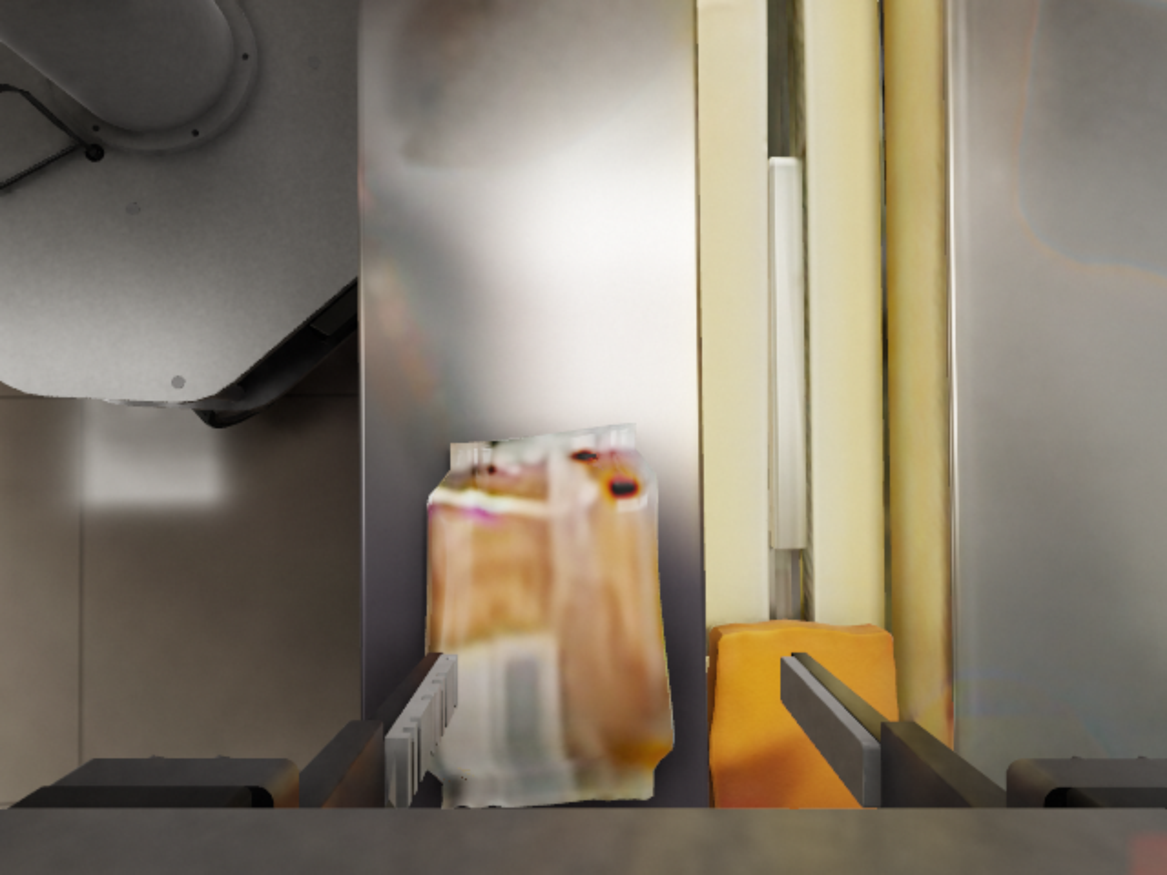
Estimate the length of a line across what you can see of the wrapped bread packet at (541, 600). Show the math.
Real span ≈ 11.3 cm
Opposite edges: (532, 435), (553, 803)
Span in pixels = √((553 − 532)² + (803 − 435)²) = 369 px
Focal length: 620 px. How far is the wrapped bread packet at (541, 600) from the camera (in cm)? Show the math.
Depth = focal length × real span / span in pixels = 620 × 11.3 / 369 = 19.0 cm
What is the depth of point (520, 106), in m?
0.210
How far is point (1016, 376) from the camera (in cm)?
22.4
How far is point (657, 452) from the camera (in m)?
0.212
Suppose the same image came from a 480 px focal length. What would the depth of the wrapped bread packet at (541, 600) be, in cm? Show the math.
Depth = focal length × real span / span in pixels = 480 × 11.3 / 369 = 14.7 cm
